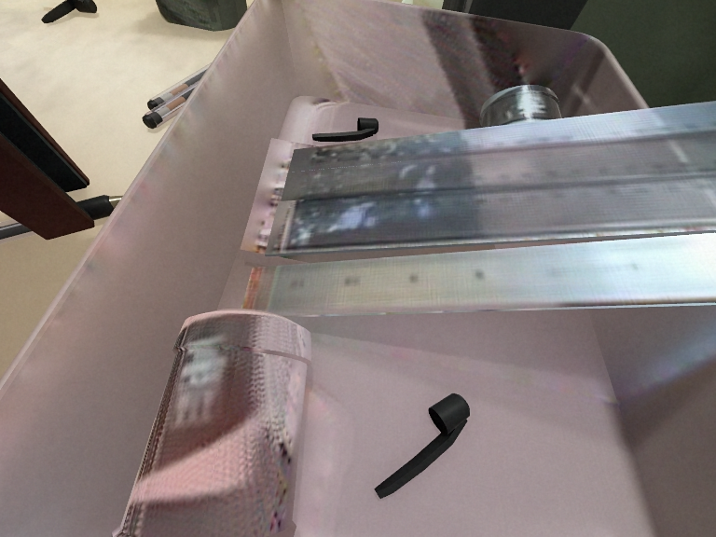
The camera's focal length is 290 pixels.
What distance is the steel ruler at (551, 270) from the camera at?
11.8 cm
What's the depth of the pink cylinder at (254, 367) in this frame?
9.4 cm
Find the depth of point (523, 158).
14.8 cm
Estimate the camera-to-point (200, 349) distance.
9.6 cm
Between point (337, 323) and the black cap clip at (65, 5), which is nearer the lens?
point (337, 323)
